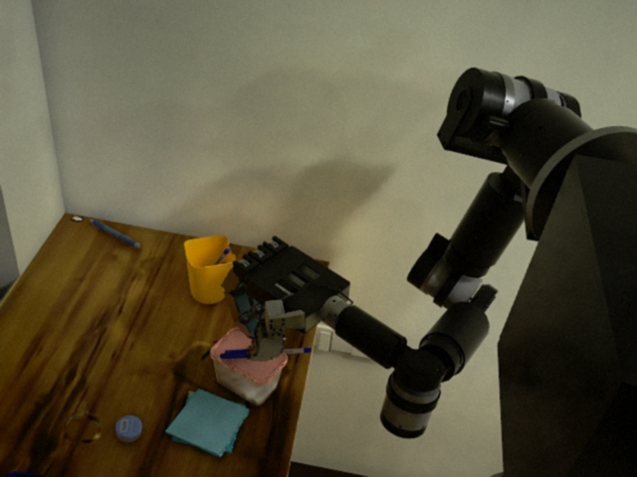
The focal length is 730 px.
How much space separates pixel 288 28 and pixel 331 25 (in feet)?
0.230

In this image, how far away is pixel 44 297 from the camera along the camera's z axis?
1.296 m

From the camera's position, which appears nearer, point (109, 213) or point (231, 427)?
point (231, 427)

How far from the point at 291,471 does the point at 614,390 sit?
5.015 feet

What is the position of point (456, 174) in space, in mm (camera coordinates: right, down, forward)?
(241, -112, 1272)

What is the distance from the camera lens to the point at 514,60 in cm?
112.0

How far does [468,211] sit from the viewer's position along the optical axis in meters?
1.119

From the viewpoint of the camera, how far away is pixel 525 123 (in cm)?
90.0

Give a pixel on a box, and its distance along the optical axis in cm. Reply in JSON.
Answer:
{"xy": [248, 393], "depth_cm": 115.6}

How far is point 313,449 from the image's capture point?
73.18 inches

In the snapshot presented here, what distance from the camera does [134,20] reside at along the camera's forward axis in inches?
46.28

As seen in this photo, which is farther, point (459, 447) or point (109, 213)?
point (459, 447)

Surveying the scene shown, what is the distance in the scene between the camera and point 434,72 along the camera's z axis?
3.784 ft

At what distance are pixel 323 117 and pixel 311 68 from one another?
94mm

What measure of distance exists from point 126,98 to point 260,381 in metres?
0.549

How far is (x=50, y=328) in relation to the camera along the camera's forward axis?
4.082 feet

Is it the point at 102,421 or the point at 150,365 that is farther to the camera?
the point at 150,365

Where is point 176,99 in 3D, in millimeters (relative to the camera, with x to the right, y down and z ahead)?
(-246, -241, 1261)
